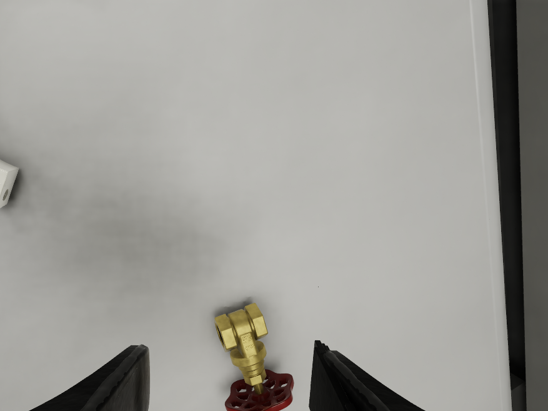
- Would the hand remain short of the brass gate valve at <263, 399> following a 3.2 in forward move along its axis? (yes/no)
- yes
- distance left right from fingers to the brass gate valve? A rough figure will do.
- right 1 in
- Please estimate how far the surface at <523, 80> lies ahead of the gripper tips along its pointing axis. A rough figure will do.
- 7 in
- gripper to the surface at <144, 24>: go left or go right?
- left
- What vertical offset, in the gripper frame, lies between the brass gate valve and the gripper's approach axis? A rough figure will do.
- down 4 in
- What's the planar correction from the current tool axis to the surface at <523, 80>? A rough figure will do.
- right 9 in / up 5 in
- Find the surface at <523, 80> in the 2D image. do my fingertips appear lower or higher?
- lower
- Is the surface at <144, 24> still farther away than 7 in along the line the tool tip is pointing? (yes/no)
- no
